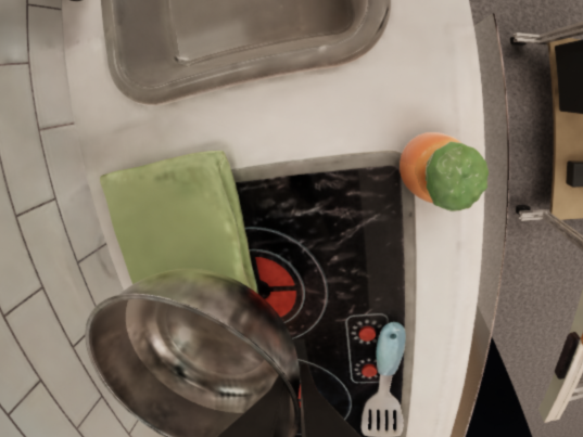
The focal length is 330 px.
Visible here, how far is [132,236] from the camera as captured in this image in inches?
8.81

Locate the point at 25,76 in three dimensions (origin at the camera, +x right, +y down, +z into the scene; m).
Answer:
(-0.182, -0.100, 0.163)

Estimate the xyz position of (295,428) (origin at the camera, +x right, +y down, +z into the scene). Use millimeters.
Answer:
(1, 101, 138)

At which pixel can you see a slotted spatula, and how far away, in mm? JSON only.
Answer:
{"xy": [392, 355], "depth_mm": 208}

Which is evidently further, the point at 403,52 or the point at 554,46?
the point at 554,46

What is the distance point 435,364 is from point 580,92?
2.189 ft

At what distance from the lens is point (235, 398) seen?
0.641ft

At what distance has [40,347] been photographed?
164 mm

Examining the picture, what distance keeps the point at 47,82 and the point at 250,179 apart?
6.76 inches

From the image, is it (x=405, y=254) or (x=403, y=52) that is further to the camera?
(x=405, y=254)

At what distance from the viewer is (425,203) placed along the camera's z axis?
0.606 feet

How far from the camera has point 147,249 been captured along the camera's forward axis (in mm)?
225

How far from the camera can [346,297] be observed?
0.21 meters

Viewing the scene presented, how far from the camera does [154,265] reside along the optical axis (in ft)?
0.75

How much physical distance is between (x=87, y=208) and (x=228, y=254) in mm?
124

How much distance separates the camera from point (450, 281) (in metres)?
0.20

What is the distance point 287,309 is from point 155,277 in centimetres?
10.4

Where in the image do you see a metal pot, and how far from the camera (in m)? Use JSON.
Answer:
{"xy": [229, 344], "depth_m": 0.187}

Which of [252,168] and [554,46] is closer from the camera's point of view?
[252,168]
